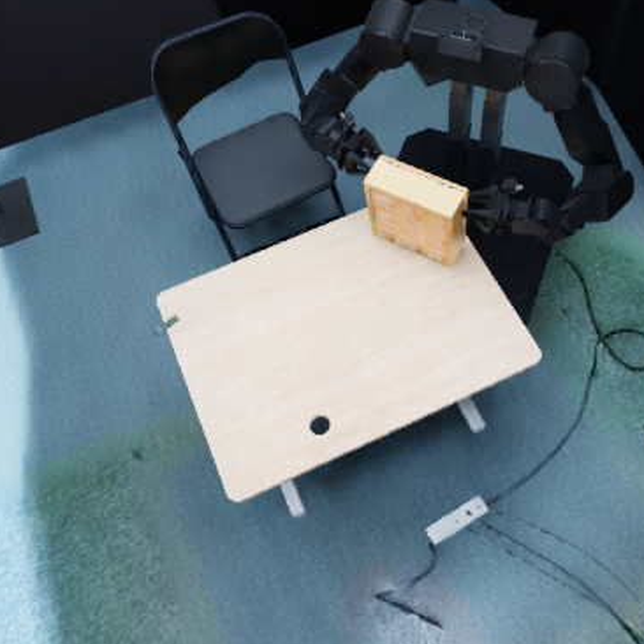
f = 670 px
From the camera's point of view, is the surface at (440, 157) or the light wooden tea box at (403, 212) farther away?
the surface at (440, 157)
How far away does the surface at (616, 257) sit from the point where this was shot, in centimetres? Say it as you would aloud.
two hundred thirty-two centimetres
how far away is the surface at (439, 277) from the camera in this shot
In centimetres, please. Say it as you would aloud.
one hundred sixty-eight centimetres
